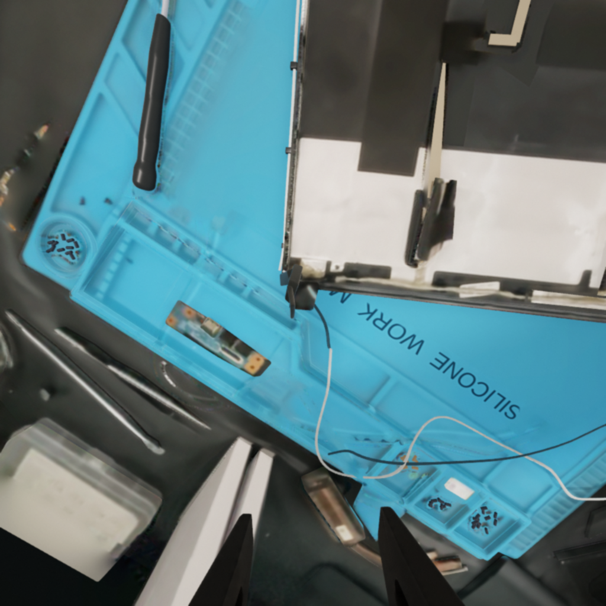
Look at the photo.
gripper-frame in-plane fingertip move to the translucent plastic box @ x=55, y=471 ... Left by 19.4 cm, down by 8.8 cm
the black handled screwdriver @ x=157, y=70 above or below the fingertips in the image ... Above
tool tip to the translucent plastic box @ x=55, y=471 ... 23.5 cm
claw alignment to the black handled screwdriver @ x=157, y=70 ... Left by 8.8 cm, up by 17.9 cm
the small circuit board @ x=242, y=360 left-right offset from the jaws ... Left by 4.8 cm
